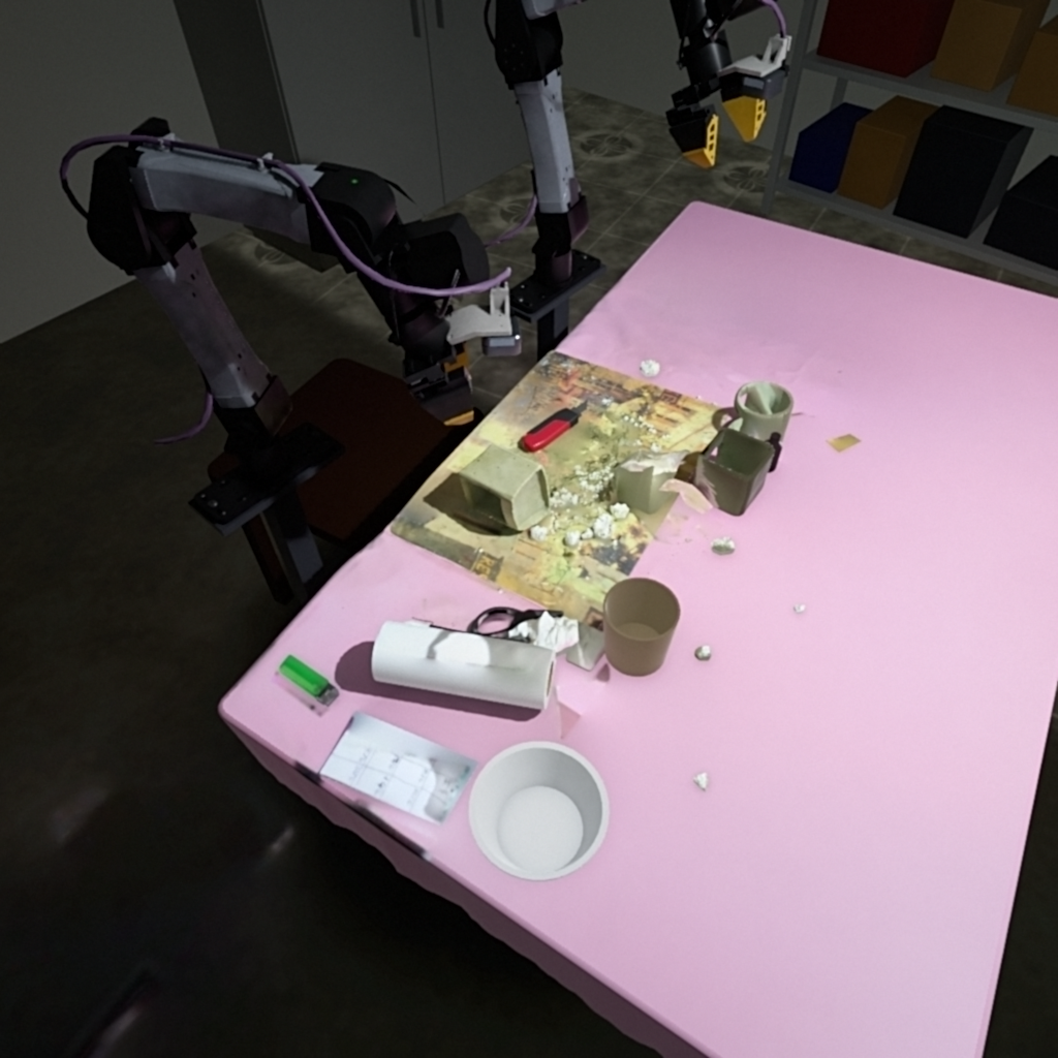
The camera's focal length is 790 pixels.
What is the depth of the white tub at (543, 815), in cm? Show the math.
Physical span ≈ 13.0 cm
Edge pixels: (539, 741), (539, 881)
Span in the image = 881 - 741 = 140 px
Depth = focal length · physical span / span in the image = 790 · 13.0 / 140 = 73.4 cm
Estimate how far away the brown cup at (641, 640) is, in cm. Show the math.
Physical span ≈ 11.2 cm
Edge pixels: (641, 577), (641, 676)
Span in the image = 676 - 577 = 99 px
Depth = focal length · physical span / span in the image = 790 · 11.2 / 99 = 89.4 cm
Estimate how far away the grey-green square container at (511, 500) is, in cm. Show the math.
Physical span ≈ 12.8 cm
Edge pixels: (465, 466), (550, 508)
Span in the image = √((550 - 465)² + (508 - 466)²) = 95 px
Depth = focal length · physical span / span in the image = 790 · 12.8 / 95 = 106.4 cm
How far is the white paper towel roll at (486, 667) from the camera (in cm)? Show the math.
Physical span ≈ 19.6 cm
Edge pixels: (374, 648), (552, 679)
Span in the image = √((552 - 374)² + (679 - 648)²) = 181 px
Depth = focal length · physical span / span in the image = 790 · 19.6 / 181 = 85.5 cm
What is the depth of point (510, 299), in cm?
136.2
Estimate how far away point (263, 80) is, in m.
2.199
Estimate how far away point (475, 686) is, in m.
0.846
